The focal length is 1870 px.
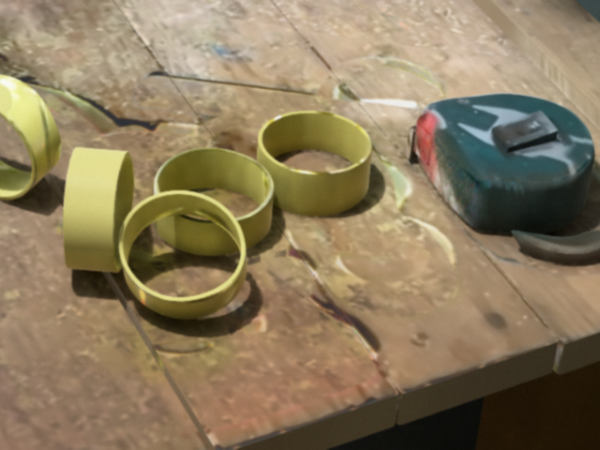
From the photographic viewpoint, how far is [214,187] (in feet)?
2.764

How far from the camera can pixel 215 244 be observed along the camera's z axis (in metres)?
0.800

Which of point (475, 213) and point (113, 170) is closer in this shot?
point (113, 170)

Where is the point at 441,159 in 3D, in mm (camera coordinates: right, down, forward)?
(63, -29, 838)

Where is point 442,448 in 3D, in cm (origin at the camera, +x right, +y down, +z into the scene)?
(11.6, 18.2, 152.2)

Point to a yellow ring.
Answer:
[254,178]

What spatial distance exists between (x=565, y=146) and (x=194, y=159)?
0.165 metres

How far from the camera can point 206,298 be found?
757 mm

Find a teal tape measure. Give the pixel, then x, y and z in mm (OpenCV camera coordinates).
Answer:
(511, 181), at (92, -19, 811)

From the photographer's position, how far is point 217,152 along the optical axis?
0.830 meters

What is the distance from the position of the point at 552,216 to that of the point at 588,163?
0.028m

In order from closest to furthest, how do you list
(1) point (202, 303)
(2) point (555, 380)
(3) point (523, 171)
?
(1) point (202, 303) < (3) point (523, 171) < (2) point (555, 380)

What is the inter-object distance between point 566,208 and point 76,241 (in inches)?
8.61

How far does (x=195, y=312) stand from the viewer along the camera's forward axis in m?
0.767

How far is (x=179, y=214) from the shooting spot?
0.794 m

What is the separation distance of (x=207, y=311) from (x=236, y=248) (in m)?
0.045

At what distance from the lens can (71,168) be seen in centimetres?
76.6

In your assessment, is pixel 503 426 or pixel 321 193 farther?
pixel 503 426

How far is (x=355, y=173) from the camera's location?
0.825m
